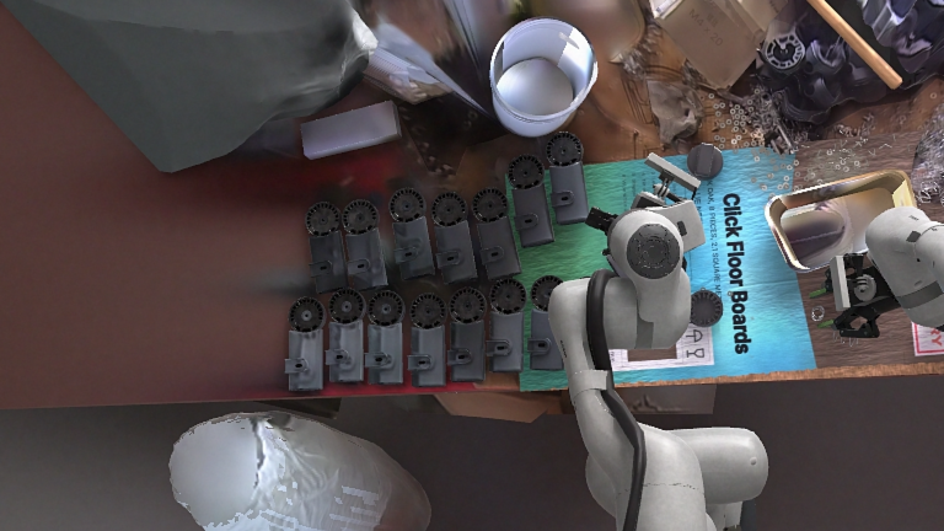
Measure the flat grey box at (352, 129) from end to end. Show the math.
Real size ≈ 17.8 cm
Edge pixels: (302, 141), (398, 119)
Size in pixels = √((398 - 302)² + (141 - 119)²) = 98 px
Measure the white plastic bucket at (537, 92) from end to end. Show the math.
Real size ≈ 17.4 cm
Edge pixels: (500, 40), (576, 107)
Size in pixels = √((576 - 500)² + (107 - 40)²) = 101 px
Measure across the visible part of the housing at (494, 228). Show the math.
Real size ≈ 16.9 cm
Edge pixels: (487, 186), (504, 277)
Size in pixels = √((504 - 487)² + (277 - 186)²) = 93 px
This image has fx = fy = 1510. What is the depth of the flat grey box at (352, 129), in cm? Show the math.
Distance from the camera = focal length · real size / size in pixels = 1510 · 17.8 / 98 = 274.3 cm
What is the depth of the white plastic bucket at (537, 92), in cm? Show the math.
Distance from the camera = focal length · real size / size in pixels = 1510 · 17.4 / 101 = 260.1 cm
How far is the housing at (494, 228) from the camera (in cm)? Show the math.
Distance from the camera = focal length · real size / size in pixels = 1510 · 16.9 / 93 = 274.4 cm
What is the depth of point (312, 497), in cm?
268.2
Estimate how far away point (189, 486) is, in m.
2.604
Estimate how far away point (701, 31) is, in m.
2.551
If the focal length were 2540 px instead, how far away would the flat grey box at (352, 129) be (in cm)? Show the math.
Distance from the camera = focal length · real size / size in pixels = 2540 · 17.8 / 98 = 461.3 cm
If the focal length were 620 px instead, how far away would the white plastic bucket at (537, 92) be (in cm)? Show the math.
Distance from the camera = focal length · real size / size in pixels = 620 · 17.4 / 101 = 106.8 cm
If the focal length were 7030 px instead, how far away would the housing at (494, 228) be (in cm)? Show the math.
Distance from the camera = focal length · real size / size in pixels = 7030 · 16.9 / 93 = 1277.5 cm
